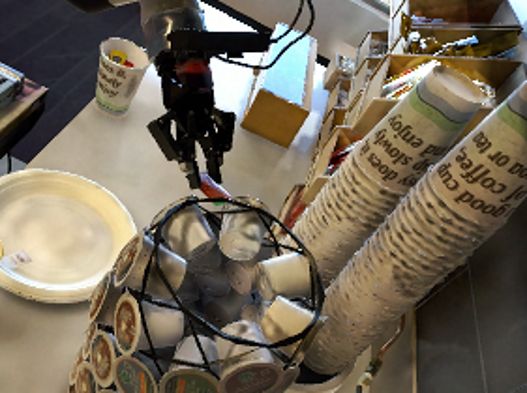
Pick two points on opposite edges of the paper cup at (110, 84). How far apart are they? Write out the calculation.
True size ~ 13.2 cm
Edge pixels: (97, 111), (131, 43)
Apparent size = sqrt((131 - 97)**2 + (111 - 43)**2) = 76 px
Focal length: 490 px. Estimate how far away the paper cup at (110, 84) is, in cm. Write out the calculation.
Distance from the camera = focal length * true size / apparent size = 490 * 13.2 / 76 = 85.1 cm
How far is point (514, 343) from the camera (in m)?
0.496
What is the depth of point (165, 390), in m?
0.380
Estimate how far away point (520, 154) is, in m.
0.408
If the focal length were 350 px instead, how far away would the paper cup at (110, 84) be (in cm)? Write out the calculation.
Distance from the camera = focal length * true size / apparent size = 350 * 13.2 / 76 = 60.8 cm
